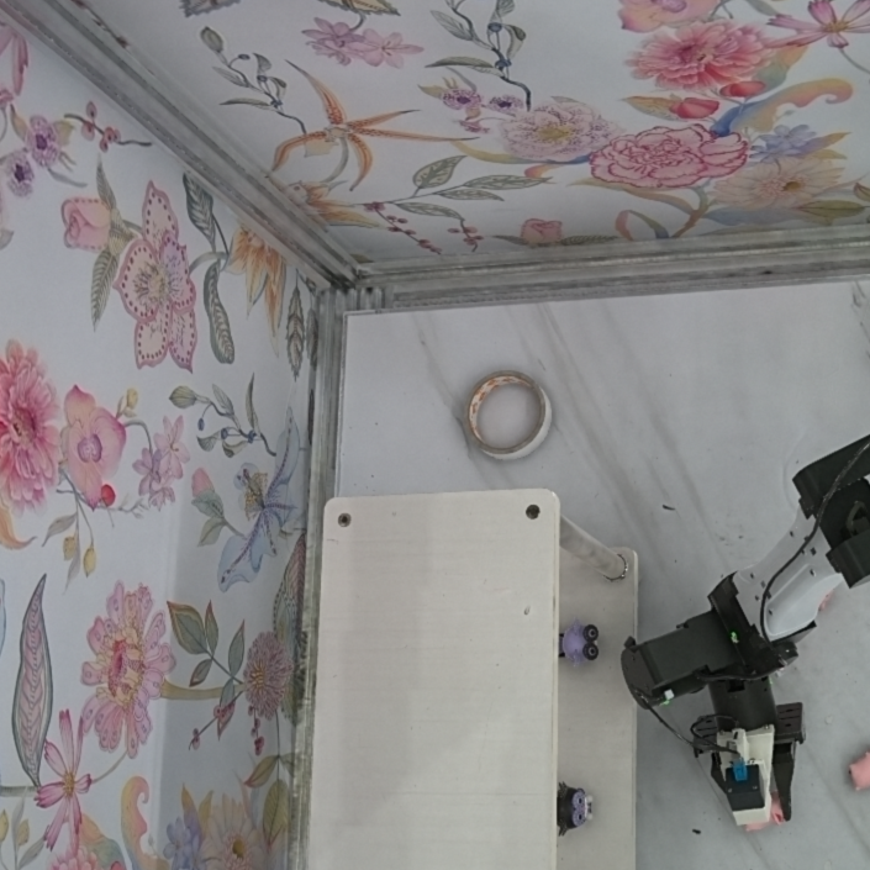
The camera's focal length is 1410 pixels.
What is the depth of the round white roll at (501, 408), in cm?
150.5
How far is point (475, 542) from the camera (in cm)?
111.1
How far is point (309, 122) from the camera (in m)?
1.303
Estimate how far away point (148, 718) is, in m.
1.275
